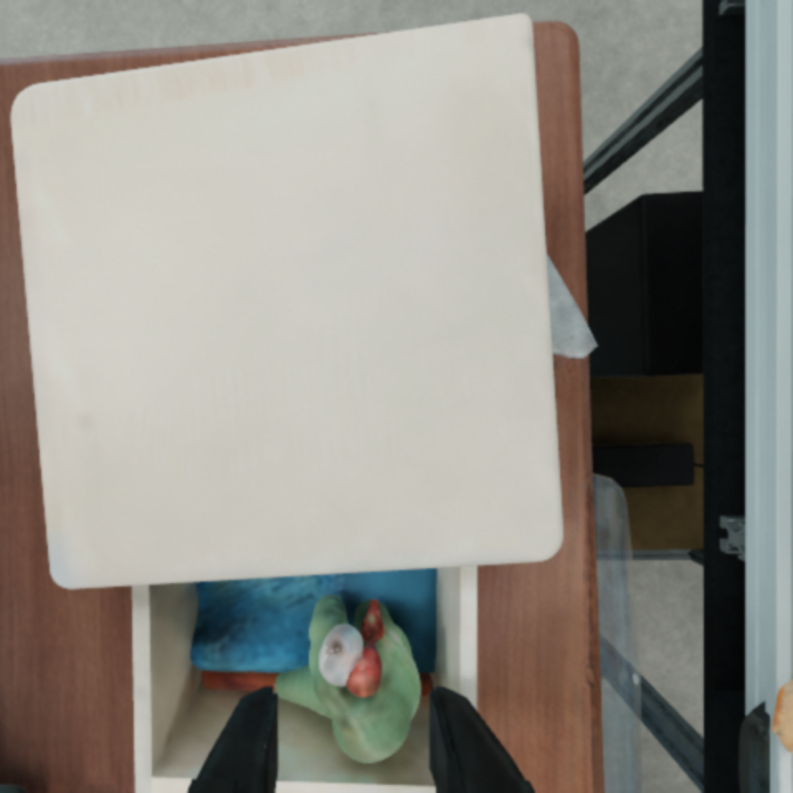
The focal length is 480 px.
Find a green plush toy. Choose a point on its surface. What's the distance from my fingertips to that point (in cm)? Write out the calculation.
Where the fingertips would meet: pixel (353, 718), depth ≈ 14.8 cm
Green plush toy: pixel (374, 655), depth ≈ 15.7 cm
Ahead = object depth - fingertip depth = 15.7 - 14.8 = 0.9 cm
Right of the fingertips ≈ 0.7 cm
Down from the fingertips ≈ -1.5 cm
Total distance = √(ahead² + right² + down²) = √(0.9² + 0.7² + (-1.5)²) = 1.9 cm
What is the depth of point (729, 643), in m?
0.27
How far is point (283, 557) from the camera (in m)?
0.14
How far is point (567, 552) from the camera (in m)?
0.24
